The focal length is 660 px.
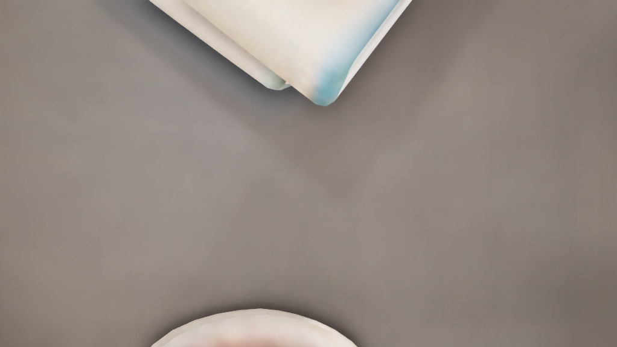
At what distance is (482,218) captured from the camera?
175mm

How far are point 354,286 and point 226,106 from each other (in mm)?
58

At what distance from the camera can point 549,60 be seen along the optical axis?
18.1cm

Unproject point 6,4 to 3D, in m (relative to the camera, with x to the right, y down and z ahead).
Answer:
(-0.080, -0.045, 0.175)

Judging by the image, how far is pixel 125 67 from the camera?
0.174 metres

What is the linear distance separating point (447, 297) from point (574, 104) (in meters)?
0.064

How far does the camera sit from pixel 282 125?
17.5 cm

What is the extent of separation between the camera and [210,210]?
172 mm

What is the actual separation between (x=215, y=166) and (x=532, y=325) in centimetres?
9.3

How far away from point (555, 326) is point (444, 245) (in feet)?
0.119

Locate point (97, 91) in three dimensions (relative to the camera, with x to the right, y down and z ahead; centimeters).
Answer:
(-5.6, -2.2, 17.3)

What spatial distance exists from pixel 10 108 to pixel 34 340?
60mm

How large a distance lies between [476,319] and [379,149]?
0.051 metres

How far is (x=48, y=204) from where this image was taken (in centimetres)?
17.0

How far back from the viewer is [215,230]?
0.561 ft

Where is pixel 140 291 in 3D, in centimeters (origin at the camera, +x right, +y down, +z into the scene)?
(-4.3, 3.0, 16.8)

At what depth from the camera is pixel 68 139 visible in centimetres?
17.2

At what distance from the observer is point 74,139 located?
0.172 meters
